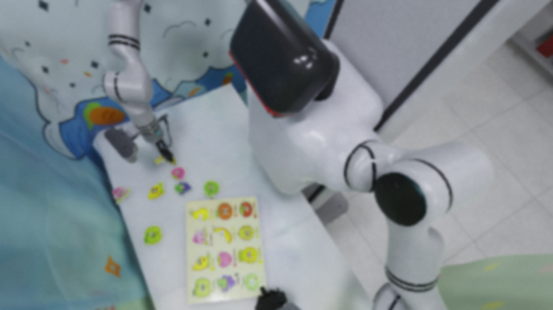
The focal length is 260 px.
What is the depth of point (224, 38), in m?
0.847
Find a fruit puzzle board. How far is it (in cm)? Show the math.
Pixel: (209, 237)
Opposite edges: (219, 199), (227, 300)
Apparent size = sqrt((227 - 219)^2 + (300 - 199)^2) = 101 px
Real size ≈ 29.7 cm
Depth = focal length * real size / apparent size = 260 * 29.7 / 101 = 76.5 cm
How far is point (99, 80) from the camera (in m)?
0.750
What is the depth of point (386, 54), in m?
0.406
